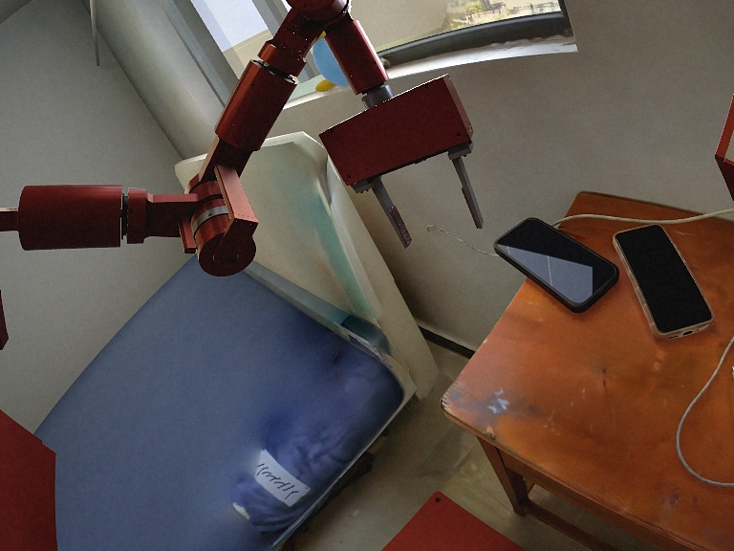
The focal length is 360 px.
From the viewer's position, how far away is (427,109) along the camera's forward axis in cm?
34.2

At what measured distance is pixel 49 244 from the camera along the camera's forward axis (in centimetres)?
25.1

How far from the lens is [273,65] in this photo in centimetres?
30.7

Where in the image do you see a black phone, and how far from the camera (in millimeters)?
(564, 271), 384 millimeters

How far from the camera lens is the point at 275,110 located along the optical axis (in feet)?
1.123

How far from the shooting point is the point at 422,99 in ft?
1.106

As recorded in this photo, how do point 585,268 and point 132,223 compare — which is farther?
point 585,268

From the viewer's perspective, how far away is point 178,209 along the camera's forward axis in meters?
0.340

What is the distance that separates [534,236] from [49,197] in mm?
568

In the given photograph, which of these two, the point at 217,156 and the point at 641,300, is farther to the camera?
the point at 217,156

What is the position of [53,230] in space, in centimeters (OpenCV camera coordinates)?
(-29.7, -4.3, 24.5)

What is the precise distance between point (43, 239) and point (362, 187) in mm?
364

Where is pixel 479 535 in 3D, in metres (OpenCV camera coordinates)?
(0.237, 0.548, 0.592)

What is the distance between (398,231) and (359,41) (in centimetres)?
23.9

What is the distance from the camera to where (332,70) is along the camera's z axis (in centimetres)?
67.7

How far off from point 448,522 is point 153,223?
78.6 centimetres

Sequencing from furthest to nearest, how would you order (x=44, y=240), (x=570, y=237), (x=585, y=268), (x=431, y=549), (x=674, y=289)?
(x=431, y=549), (x=570, y=237), (x=585, y=268), (x=674, y=289), (x=44, y=240)

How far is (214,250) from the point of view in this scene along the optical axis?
333 mm
